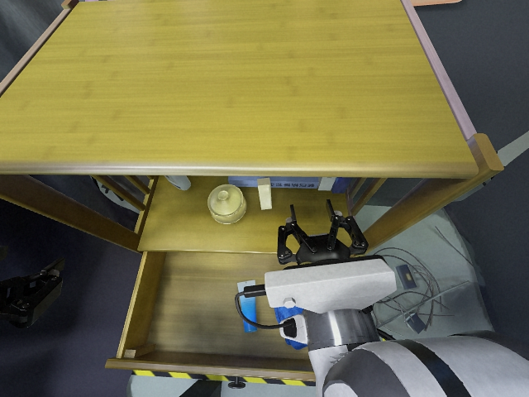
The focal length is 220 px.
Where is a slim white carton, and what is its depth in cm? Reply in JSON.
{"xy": [262, 191], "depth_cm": 53.0}
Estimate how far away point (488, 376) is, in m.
0.160
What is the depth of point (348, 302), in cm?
25.2
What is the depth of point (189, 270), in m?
0.684
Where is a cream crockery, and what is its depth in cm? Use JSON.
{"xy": [225, 202], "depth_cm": 55.5}
